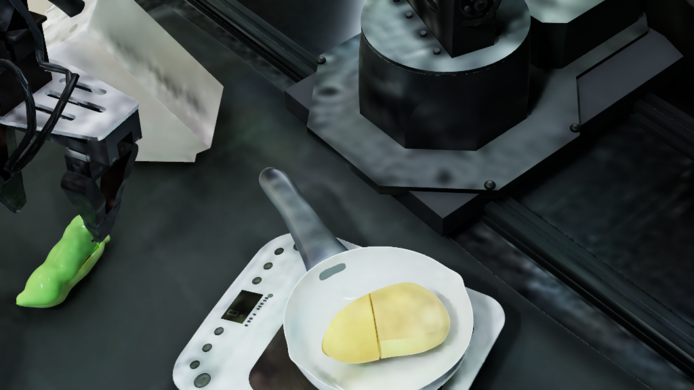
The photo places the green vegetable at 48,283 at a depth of 75.6 cm.
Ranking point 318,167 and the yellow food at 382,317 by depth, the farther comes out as point 318,167.
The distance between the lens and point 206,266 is 79.9 cm.
